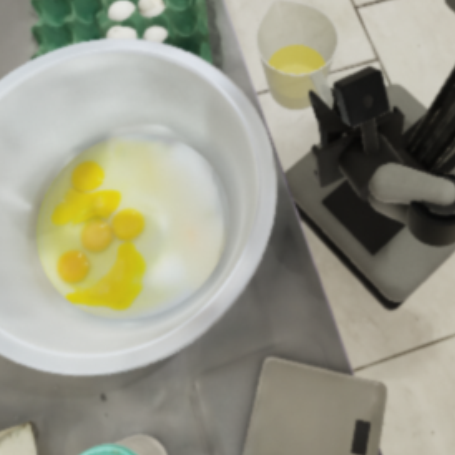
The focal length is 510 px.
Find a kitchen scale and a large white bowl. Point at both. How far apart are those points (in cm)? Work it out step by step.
Kitchen scale: at (318, 434), depth ~ 63.7 cm
Large white bowl: at (168, 210), depth ~ 72.9 cm
Gap across the image ~ 34.6 cm
Depth gap = 72.9 - 63.7 = 9.2 cm
Total distance = sqrt(gap across the image**2 + depth gap**2) = sqrt(34.6**2 + 9.2**2) = 35.8 cm
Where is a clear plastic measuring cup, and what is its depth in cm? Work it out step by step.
Location: (308, 34)
Edges: (297, 1), (297, 109)
Apparent size = 109 - 1 = 108 px
Real size ~ 12.9 cm
Depth = focal length * real size / apparent size = 510 * 12.9 / 108 = 60.9 cm
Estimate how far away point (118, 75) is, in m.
0.683
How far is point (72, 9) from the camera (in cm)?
79.5
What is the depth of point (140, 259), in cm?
70.7
